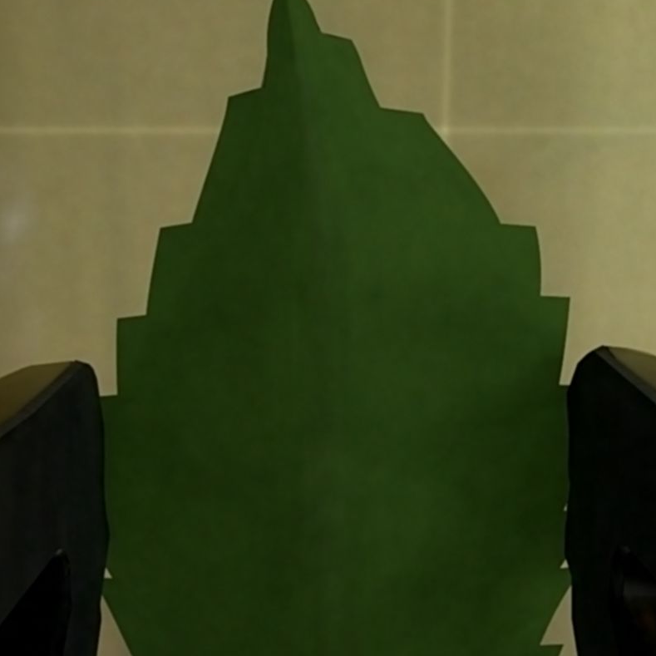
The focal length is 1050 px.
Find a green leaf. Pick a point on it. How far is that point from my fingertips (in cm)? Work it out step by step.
Where the fingertips would meet: pixel (334, 424), depth: about 7.7 cm
Green leaf: pixel (342, 579), depth: about 7.1 cm
Forward = object depth - fingertip depth = 7.1 - 7.7 = -0.6 cm
Right of the fingertips: about 0.0 cm
Down from the fingertips: about 1.0 cm
Straight-line distance = sqrt(forward^2 + right^2 + down^2) = sqrt((-0.6)^2 + 0.0^2 + 1.0^2) = 1.2 cm
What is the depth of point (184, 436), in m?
0.07
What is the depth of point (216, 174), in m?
0.07
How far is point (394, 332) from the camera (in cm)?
6.8
